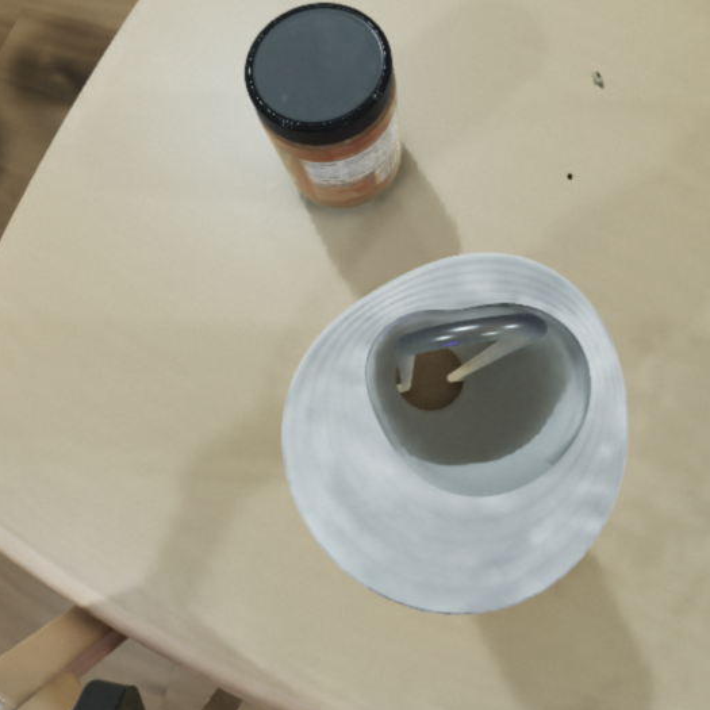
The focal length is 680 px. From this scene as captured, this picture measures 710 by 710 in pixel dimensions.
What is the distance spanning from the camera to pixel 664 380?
1.317ft

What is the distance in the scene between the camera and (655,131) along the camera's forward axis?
1.360 feet

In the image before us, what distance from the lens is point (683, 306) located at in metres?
0.404

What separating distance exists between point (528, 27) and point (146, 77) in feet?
0.916

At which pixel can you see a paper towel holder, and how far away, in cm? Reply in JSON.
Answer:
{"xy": [517, 325], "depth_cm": 13.4}

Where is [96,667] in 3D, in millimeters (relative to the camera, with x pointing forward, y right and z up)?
(1159, -489, -606)

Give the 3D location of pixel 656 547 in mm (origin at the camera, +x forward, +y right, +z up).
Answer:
(393, 185, -127)

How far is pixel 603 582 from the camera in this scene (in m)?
0.395

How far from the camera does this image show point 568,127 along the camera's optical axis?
1.380 feet

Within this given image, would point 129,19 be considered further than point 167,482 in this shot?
Yes

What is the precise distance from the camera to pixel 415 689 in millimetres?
400

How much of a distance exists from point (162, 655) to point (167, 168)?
328mm

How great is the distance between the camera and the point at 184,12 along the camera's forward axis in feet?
1.495

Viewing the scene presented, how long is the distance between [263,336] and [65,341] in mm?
141

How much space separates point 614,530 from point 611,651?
0.266 feet

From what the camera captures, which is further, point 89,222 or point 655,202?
point 89,222

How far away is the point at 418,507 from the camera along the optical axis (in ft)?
0.432

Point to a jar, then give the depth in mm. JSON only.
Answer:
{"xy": [317, 175], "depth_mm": 364}
